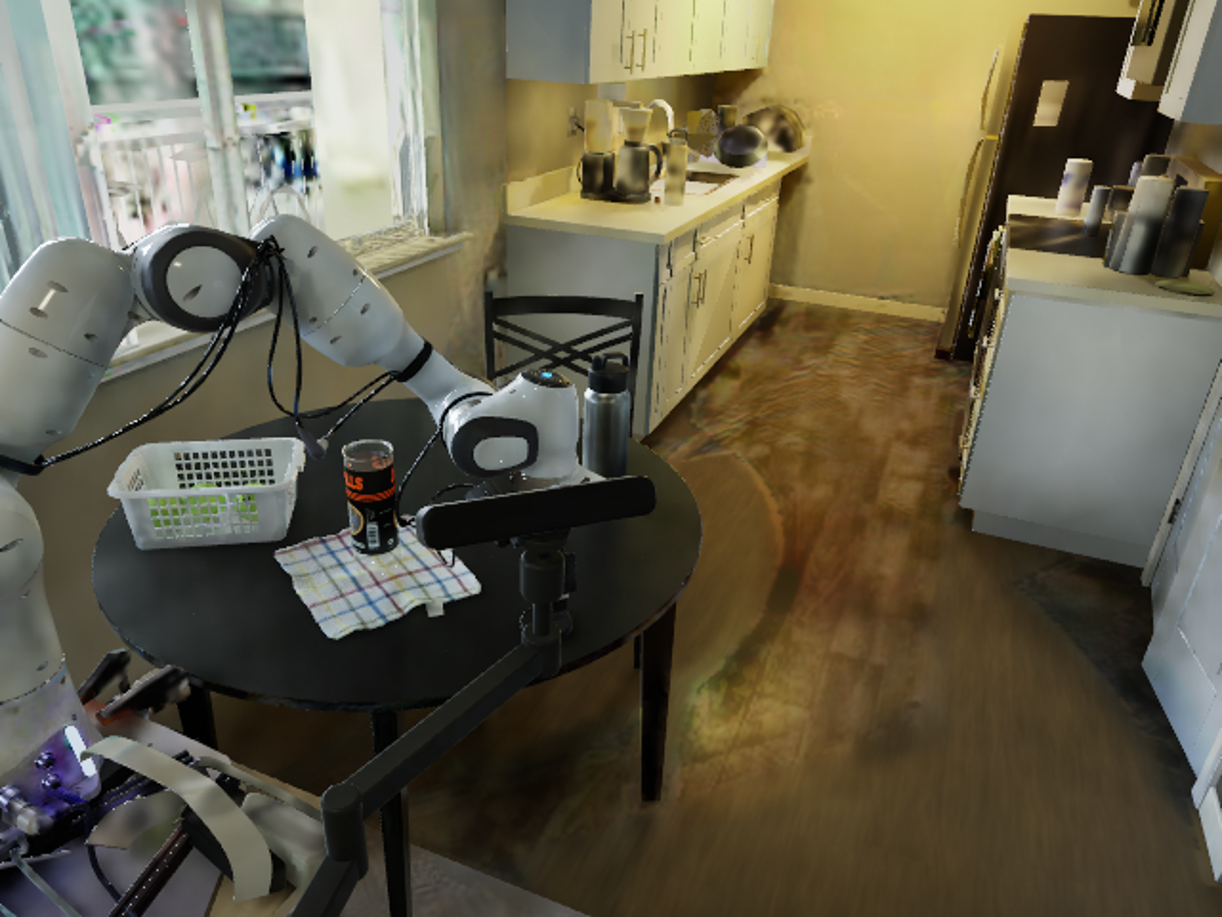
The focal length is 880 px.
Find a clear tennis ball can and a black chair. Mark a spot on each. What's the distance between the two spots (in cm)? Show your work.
Clear tennis ball can: at (371, 549), depth ≈ 138.3 cm
Black chair: at (629, 308), depth ≈ 250.5 cm
Difference across the image ≈ 71.0 cm
Depth difference = 250.5 - 138.3 = 112.2 cm
Total distance = √(difference across the image² + depth difference²) = √(71.0² + 112.2²) = 132.8 cm
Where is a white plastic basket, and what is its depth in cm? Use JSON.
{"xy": [159, 463], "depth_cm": 157.7}
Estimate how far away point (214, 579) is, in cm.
140.2
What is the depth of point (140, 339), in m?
1.985
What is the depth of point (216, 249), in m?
0.855
